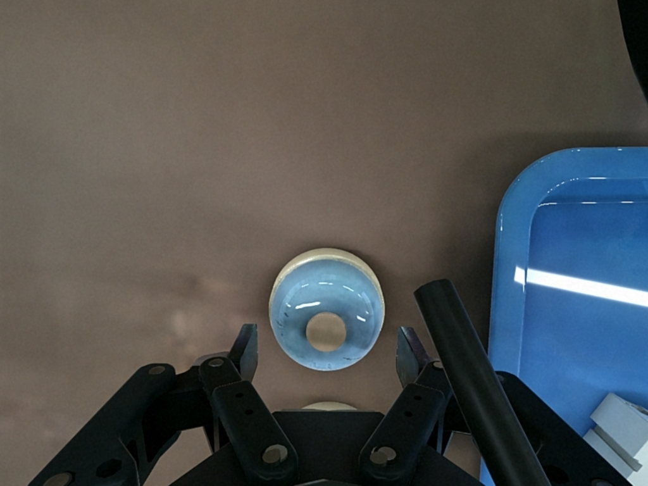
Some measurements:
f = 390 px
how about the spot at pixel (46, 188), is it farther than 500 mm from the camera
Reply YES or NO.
NO
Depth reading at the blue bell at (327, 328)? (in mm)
about 187 mm
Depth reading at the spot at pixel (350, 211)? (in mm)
about 223 mm
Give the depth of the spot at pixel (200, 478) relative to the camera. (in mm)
about 93 mm
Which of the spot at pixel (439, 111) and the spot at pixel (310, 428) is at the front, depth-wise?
the spot at pixel (310, 428)
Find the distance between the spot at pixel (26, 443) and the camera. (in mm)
about 254 mm
